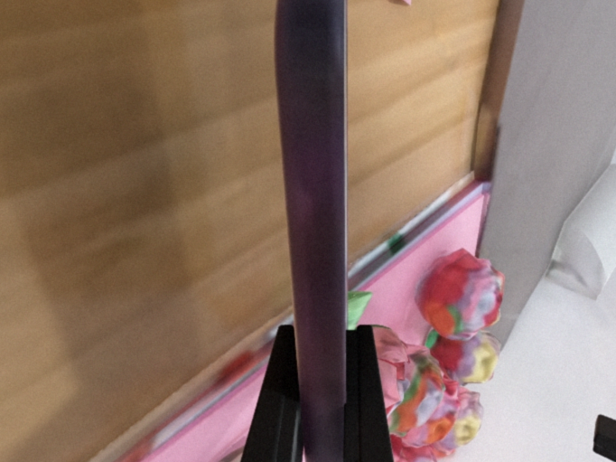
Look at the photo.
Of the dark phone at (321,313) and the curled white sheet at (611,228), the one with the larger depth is the curled white sheet.
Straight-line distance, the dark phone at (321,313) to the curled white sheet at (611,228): 529 millimeters.
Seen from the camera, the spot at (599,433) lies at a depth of 190 millimeters.
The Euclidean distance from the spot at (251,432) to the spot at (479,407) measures 345 millimeters.
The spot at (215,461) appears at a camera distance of 229 millimeters.
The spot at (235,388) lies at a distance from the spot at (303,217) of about 149 millimeters.
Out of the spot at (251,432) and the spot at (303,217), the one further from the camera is the spot at (251,432).
